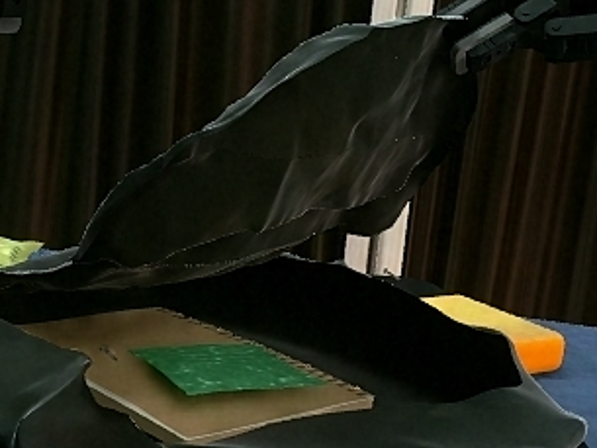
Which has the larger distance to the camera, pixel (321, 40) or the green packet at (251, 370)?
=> The green packet at (251, 370)
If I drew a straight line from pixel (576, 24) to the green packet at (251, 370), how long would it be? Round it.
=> About 26cm
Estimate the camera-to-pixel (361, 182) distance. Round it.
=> About 77cm
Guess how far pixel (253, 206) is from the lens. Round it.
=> About 67cm
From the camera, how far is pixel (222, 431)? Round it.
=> About 69cm
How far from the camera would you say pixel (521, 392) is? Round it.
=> About 71cm
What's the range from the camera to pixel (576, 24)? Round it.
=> About 71cm
